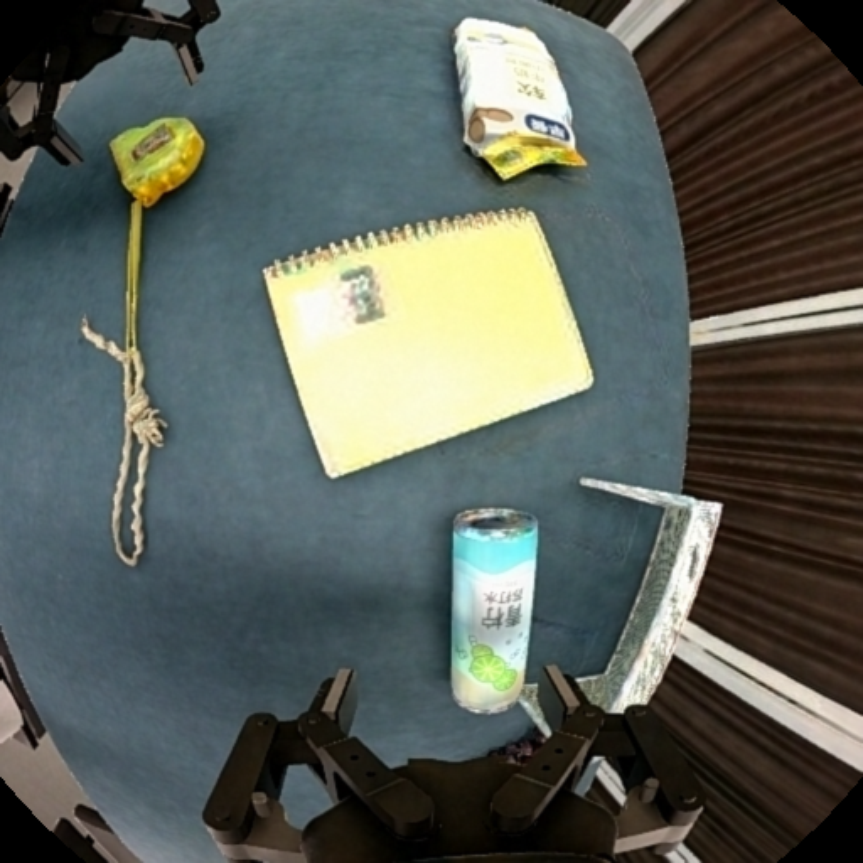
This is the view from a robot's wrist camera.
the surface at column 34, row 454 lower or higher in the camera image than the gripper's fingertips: higher
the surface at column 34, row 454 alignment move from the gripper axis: 33.5 centimetres to the left; 10.2 centimetres up
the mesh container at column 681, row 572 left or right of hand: right
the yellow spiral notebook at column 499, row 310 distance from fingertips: 23.0 centimetres
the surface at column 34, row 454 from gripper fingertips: 35.1 centimetres
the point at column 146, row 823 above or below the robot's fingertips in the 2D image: below
